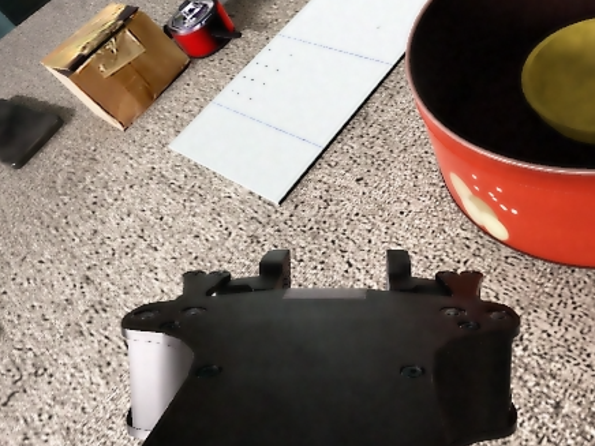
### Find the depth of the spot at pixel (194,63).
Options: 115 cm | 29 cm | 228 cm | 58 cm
58 cm

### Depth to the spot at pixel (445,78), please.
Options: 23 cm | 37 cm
37 cm

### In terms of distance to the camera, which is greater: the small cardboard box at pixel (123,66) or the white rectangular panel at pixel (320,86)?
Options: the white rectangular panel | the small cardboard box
the small cardboard box

